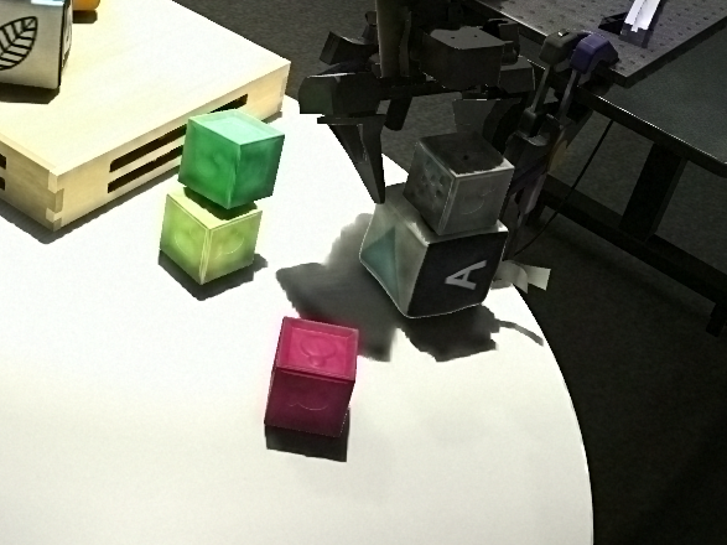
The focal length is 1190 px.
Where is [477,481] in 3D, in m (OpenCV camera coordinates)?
(0.077, 0.141, 0.810)

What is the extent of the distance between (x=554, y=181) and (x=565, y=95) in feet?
4.00

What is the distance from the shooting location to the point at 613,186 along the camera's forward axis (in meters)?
2.63

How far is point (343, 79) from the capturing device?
0.85 metres

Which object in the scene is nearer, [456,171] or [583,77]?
[456,171]

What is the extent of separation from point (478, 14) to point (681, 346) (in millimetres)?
1126

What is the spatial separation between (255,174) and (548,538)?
34.4 centimetres

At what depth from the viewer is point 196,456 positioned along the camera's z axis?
77.4cm

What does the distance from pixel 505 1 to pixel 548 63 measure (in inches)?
5.93

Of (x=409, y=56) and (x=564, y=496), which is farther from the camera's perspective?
(x=409, y=56)

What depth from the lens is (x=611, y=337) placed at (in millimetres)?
2200

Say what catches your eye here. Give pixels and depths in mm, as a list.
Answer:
- grey block (461,183): 866 mm
- patterned cube (19,31): 942 mm
- wooden tray (56,159): 909 mm
- green block (240,151): 877 mm
- pink block (318,377): 782 mm

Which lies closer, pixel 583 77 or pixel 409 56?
pixel 409 56

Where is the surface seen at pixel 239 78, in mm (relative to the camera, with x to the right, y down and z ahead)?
(-112, -175, 1068)

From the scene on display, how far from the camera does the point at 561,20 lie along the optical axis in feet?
4.24

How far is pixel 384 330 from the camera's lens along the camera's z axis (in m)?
0.92

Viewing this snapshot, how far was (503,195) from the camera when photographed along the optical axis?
2.933 feet

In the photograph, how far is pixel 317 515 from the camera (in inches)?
29.79
